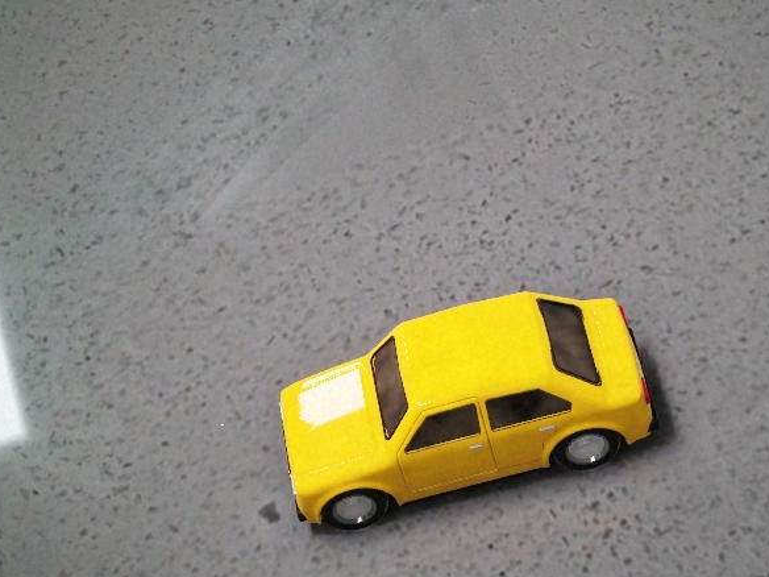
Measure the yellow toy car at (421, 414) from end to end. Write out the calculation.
Physical span: about 10.4 cm
Edges: (284, 450), (639, 357)
Span in pixels = sqrt((639 - 284)^2 + (450 - 357)^2) = 367 px
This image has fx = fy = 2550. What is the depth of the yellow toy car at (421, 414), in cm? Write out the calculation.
Depth = focal length * physical span / span in pixels = 2550 * 10.4 / 367 = 72.3 cm
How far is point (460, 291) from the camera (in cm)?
78.7
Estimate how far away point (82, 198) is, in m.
0.852
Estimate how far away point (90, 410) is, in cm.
78.4
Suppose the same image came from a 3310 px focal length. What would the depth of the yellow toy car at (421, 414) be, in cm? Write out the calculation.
Depth = focal length * physical span / span in pixels = 3310 * 10.4 / 367 = 93.8 cm
